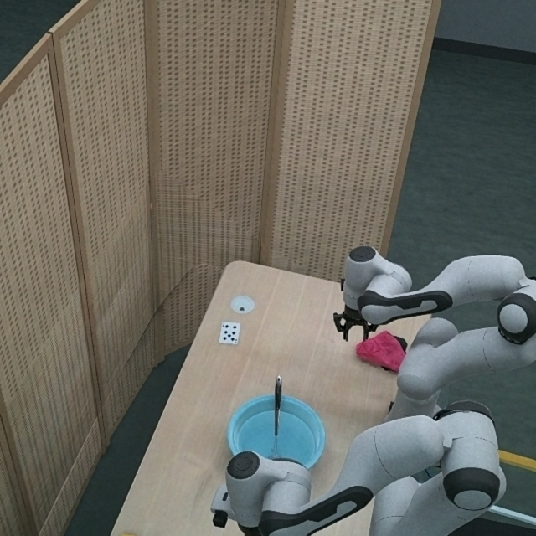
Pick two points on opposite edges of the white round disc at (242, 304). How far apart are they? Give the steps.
Actual size ~ 7.6 cm
Edges: (231, 304), (254, 304)
Size in the image = 254 - 231 = 23 px
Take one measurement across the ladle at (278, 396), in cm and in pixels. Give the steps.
Actual size ~ 14.5 cm
Edges: (278, 376), (278, 427)
Size in the image = 427 - 376 = 51 px
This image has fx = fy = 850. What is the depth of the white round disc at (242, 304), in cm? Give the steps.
Distance = focal length * actual size / size in the image = 850 * 7.6 / 23 = 280.9 cm
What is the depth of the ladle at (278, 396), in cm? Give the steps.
Distance = focal length * actual size / size in the image = 850 * 14.5 / 51 = 241.7 cm
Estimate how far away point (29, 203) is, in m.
2.06
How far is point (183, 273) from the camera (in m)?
3.24
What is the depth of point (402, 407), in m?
2.31
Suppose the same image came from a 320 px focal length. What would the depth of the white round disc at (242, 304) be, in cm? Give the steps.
Distance = focal length * actual size / size in the image = 320 * 7.6 / 23 = 105.7 cm
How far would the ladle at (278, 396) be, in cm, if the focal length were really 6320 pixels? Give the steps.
Distance = focal length * actual size / size in the image = 6320 * 14.5 / 51 = 1796.9 cm
